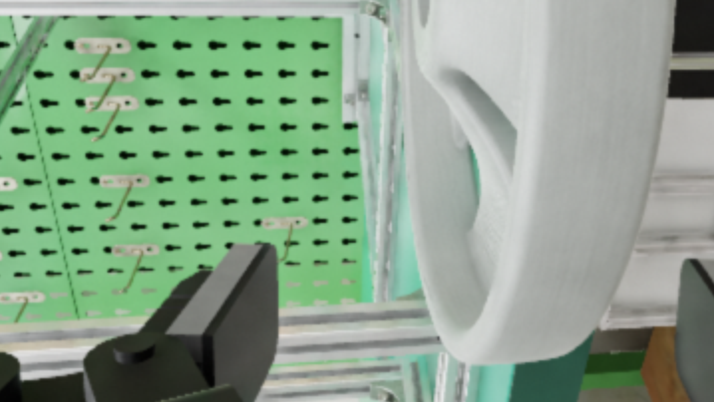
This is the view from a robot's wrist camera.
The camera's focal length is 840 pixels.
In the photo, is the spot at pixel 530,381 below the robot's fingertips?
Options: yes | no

yes

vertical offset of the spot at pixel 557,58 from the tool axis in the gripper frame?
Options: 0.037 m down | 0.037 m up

0.037 m up

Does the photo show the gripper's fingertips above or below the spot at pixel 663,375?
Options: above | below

above

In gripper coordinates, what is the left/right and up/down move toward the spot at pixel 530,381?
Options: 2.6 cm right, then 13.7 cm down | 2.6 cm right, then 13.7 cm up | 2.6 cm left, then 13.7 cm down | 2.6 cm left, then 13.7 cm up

2.6 cm right, then 13.7 cm down

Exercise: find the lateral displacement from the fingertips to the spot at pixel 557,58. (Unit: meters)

0.019 m right

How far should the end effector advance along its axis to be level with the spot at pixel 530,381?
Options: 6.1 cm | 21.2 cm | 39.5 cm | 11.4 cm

21.2 cm

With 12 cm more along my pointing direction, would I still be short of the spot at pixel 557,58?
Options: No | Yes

No

